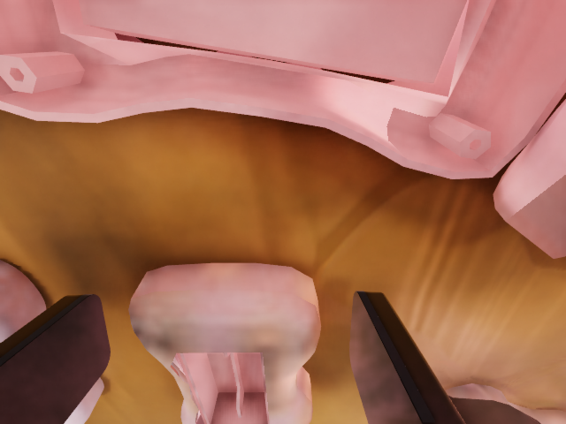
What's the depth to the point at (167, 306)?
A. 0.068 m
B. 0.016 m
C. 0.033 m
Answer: A
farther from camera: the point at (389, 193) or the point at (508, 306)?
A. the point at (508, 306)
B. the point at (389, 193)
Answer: A
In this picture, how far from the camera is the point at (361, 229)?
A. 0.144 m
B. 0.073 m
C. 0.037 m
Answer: B
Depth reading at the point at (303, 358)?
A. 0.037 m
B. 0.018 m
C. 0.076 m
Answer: C
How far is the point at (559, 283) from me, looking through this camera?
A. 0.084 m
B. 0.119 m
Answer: A
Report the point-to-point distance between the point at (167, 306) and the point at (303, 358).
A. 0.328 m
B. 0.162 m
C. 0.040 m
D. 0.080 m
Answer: C
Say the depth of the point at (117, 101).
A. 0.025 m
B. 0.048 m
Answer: B
